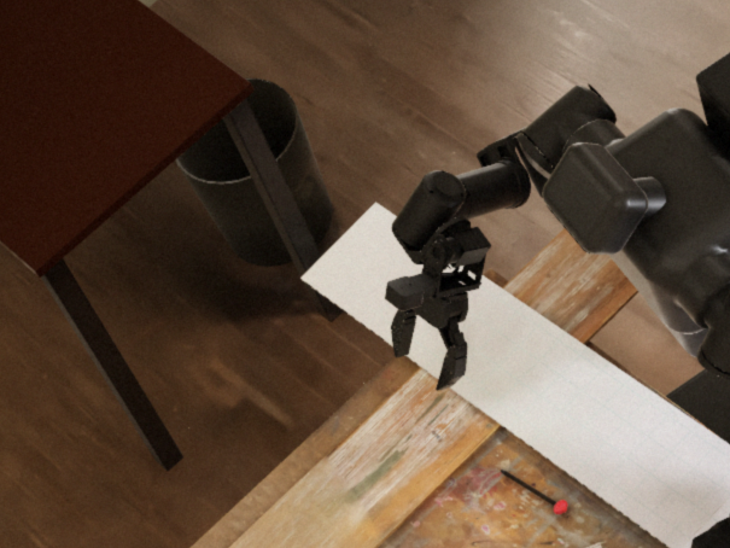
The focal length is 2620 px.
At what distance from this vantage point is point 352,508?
4322mm

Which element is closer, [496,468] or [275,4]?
[496,468]

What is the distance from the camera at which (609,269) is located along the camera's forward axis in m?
4.460

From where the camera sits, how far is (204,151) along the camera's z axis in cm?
558.1

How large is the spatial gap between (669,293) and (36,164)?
1550 millimetres

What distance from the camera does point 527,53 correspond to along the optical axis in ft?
18.910

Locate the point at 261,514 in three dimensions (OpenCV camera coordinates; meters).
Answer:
(-0.173, 0.402, 4.375)

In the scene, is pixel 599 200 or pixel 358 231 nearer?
pixel 599 200

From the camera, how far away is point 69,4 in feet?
16.913

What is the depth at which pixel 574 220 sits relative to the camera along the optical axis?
3782mm

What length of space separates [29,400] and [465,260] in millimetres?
1714

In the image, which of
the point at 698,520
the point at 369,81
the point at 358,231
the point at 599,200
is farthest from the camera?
the point at 369,81

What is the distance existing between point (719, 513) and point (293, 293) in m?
1.632

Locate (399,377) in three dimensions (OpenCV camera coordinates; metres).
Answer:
(0.060, 0.176, 4.460)

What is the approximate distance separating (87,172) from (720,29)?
1.532 m

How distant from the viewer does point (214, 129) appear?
18.297ft

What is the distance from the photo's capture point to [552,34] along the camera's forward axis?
5776 mm

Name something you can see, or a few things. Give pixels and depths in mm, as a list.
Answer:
- large white board (603, 406): 4300 mm
- black rod (562, 508): 4210 mm
- worn wooden plank (438, 429): 4367 mm
